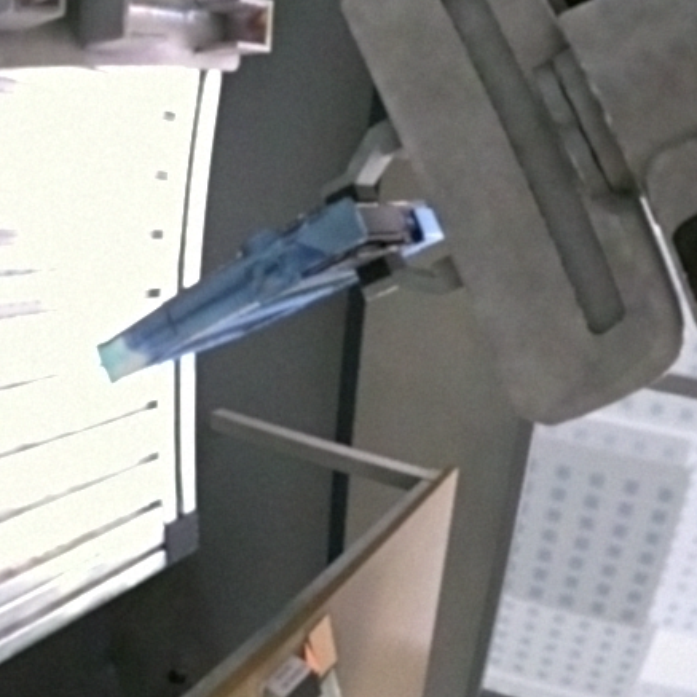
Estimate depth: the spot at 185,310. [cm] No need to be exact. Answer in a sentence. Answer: By my estimate, the spot at 185,310 is 25 cm from the camera.
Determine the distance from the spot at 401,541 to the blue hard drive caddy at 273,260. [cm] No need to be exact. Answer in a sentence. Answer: Measured point to point, the spot at 401,541 and the blue hard drive caddy at 273,260 are 106 cm apart.
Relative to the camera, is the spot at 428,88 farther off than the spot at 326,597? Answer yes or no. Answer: no
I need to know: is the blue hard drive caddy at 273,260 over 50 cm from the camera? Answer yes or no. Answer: no
